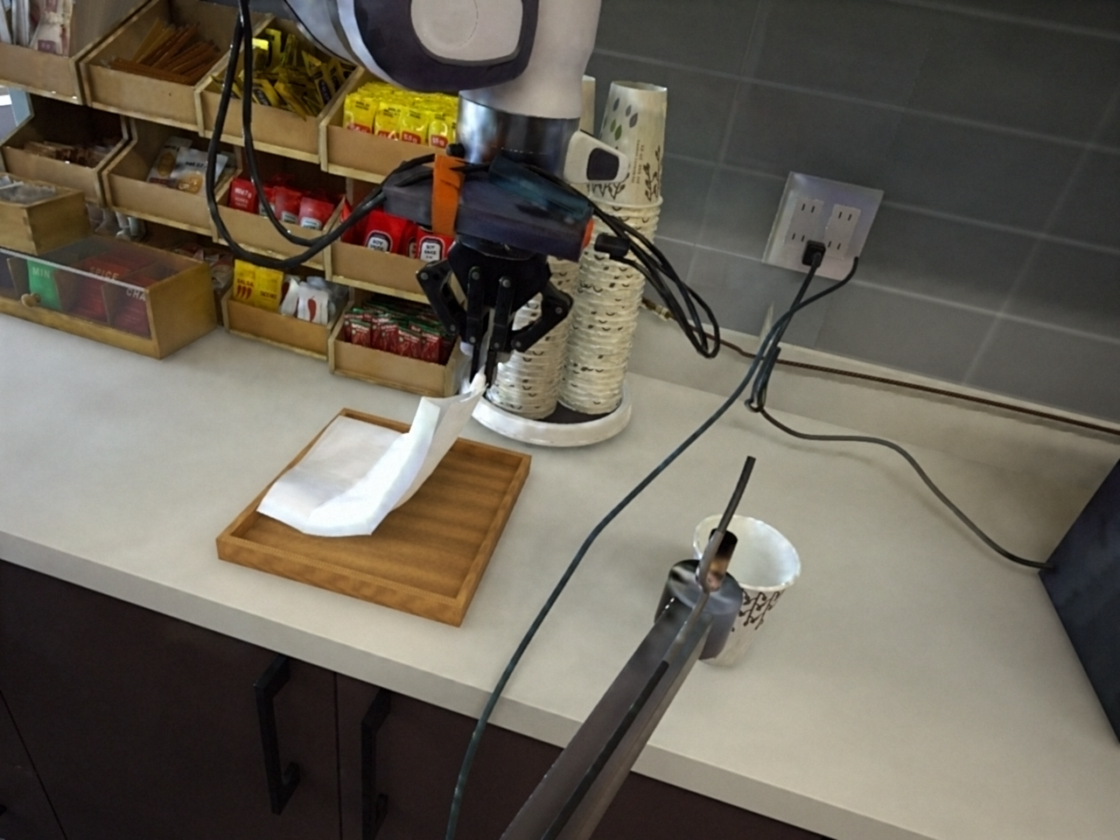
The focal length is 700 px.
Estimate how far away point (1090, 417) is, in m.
0.932
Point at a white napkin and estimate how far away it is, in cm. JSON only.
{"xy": [324, 485], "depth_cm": 70.2}
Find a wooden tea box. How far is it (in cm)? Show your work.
Pixel: (34, 286)
Endpoints: (94, 340), (122, 238)
Size in the image = √((122 − 94)² + (340 − 238)²) = 106 px
Real size ≈ 14.7 cm
Distance = focal length × real size / size in the image = 700 × 14.7 / 106 = 97.1 cm
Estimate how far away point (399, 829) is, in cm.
75.5
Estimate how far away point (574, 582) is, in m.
0.676
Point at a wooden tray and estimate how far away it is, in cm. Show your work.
Pixel: (411, 598)
Endpoints: (224, 544), (452, 608)
Size in the image = √((452 − 224)² + (608 − 544)²) = 237 px
Real size ≈ 21.3 cm
Distance = focal length × real size / size in the image = 700 × 21.3 / 237 = 62.9 cm
